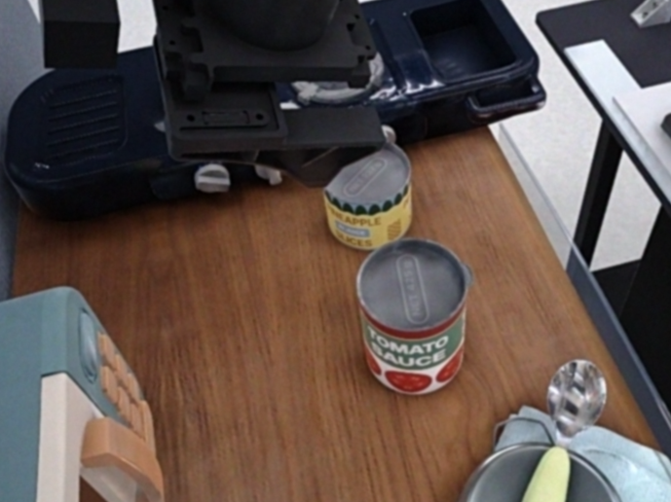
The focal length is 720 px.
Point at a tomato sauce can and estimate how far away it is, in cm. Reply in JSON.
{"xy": [427, 292], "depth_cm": 43.6}
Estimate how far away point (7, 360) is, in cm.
33.8
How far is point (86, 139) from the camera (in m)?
0.60
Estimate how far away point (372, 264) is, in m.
0.45
